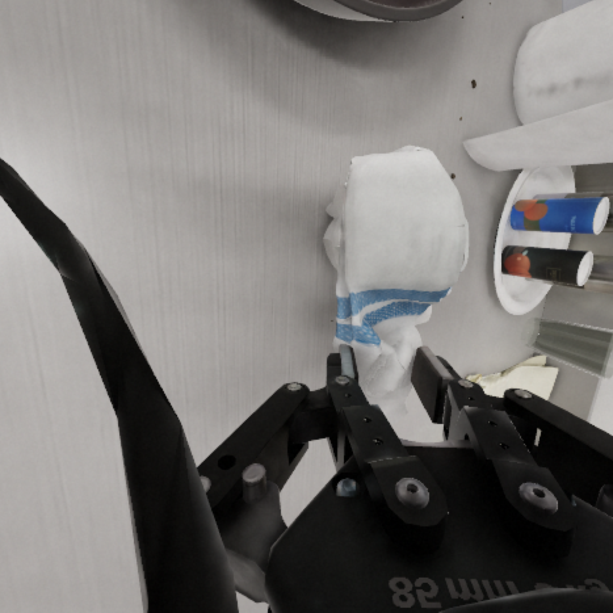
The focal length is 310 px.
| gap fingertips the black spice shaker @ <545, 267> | 332mm |
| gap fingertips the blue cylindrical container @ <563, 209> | 353mm |
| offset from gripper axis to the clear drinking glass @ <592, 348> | right 352mm and down 106mm |
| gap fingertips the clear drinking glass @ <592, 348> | 450mm |
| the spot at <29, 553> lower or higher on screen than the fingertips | lower |
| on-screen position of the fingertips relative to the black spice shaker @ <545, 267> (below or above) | below |
